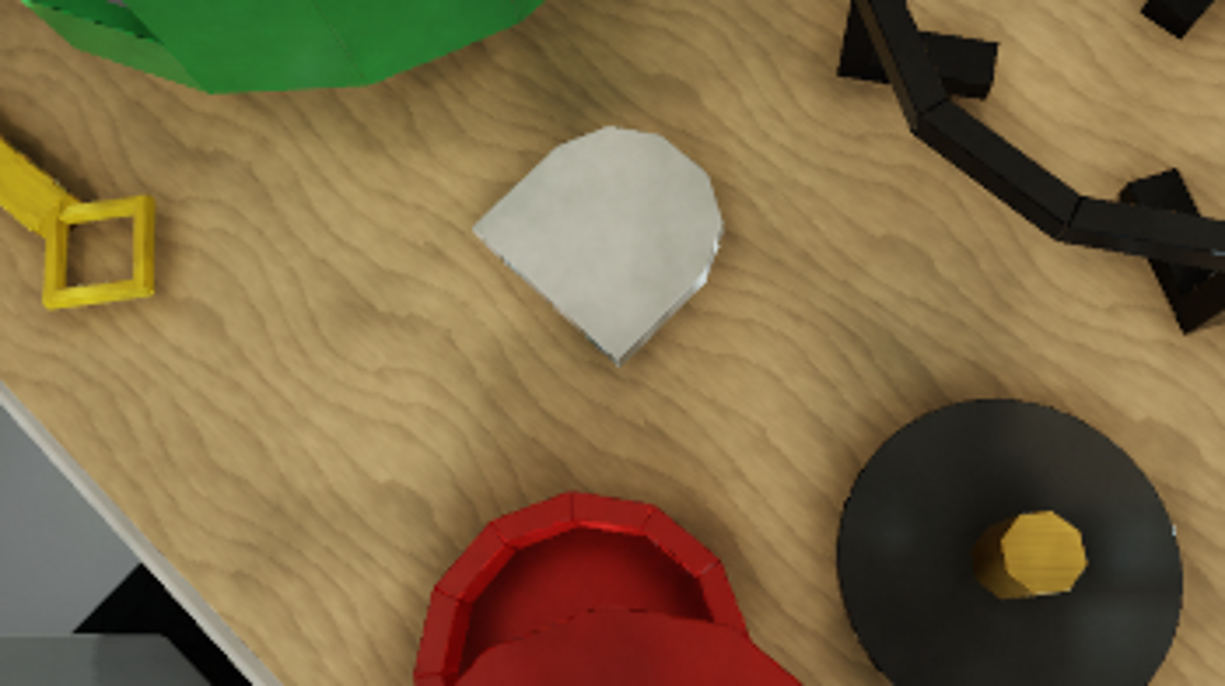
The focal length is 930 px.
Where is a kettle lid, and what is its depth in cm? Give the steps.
Pixel: (1062, 621)
Endpoints: (836, 570), (1183, 570)
Apparent size = 1183 − 836 = 347 px
Actual size ≈ 6.2 cm
Distance = focal length × actual size / apparent size = 930 × 6.2 / 347 = 16.6 cm
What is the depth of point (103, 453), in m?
0.196
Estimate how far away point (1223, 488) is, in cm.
18.0
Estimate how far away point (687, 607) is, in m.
0.174
